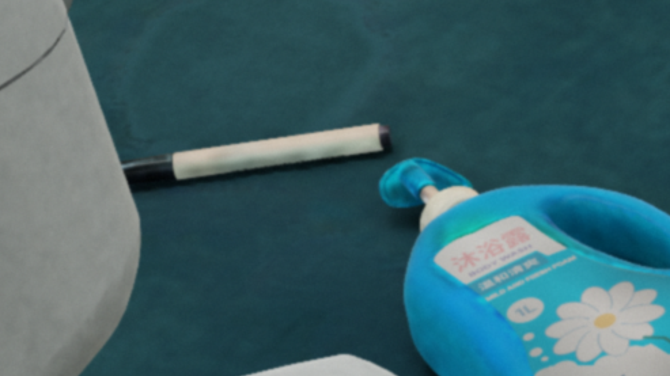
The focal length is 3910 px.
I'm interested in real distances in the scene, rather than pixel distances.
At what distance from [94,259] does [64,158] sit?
32mm

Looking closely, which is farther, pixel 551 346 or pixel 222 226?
pixel 222 226

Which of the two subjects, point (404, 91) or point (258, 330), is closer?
point (258, 330)

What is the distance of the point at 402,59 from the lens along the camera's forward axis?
2080 mm

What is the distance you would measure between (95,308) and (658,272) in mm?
685

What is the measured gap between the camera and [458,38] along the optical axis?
2.085 m

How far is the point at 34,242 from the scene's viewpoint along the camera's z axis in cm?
112.2

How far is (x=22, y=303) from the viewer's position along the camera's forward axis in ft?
3.688

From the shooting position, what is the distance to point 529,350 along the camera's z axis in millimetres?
1759

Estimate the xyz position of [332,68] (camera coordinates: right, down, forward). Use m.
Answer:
(-0.001, -0.064, 2.086)

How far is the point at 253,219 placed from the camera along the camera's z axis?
198.9cm

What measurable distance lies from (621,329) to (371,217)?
9.67 inches

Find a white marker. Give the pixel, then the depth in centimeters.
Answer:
(281, 145), 201.3 centimeters

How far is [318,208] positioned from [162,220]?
0.083 metres

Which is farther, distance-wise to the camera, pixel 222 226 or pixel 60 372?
pixel 222 226

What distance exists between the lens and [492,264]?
1.822 meters

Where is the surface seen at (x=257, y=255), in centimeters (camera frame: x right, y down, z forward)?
(-3.9, 3.4, 196.3)

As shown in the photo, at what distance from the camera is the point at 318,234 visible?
6.455 ft
